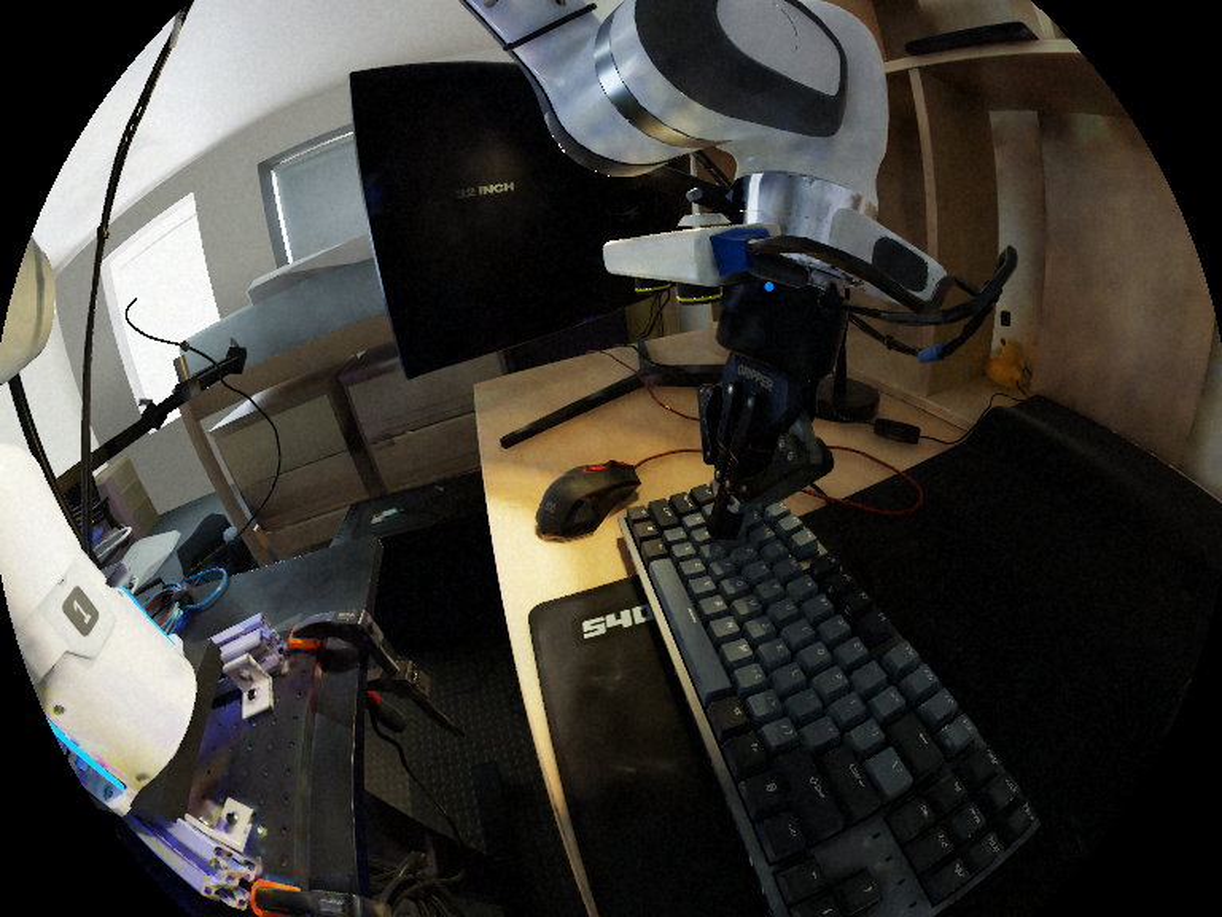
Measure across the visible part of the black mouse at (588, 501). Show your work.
Physical size: about 5.8 cm
Edge pixels: (562, 474), (605, 518)
Size in pixels = sqrt((605 - 562)^2 + (518 - 474)^2) = 62 px
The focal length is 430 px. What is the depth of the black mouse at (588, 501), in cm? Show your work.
Distance = focal length * physical size / size in pixels = 430 * 5.8 / 62 = 40.2 cm
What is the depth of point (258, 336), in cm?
116.6
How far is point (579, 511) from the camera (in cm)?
38.1
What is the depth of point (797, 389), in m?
0.211
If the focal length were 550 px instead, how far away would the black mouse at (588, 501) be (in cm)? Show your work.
Distance = focal length * physical size / size in pixels = 550 * 5.8 / 62 = 51.5 cm
